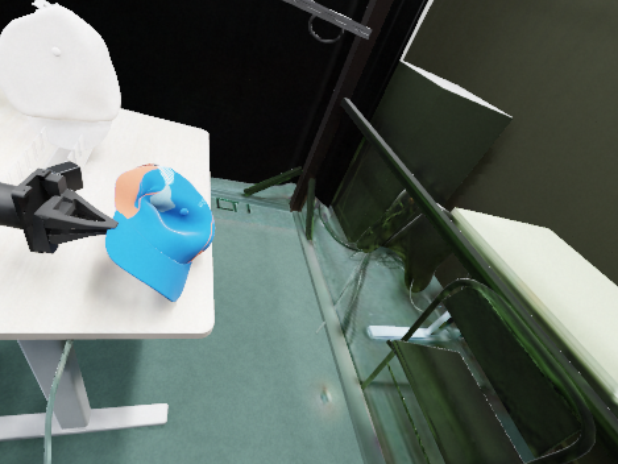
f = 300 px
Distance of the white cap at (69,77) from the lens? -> 0.564 metres
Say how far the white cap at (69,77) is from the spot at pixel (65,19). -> 0.094 metres
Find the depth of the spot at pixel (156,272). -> 0.404 metres
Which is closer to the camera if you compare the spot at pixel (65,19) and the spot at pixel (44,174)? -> The spot at pixel (44,174)
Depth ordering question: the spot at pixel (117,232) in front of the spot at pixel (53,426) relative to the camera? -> Yep
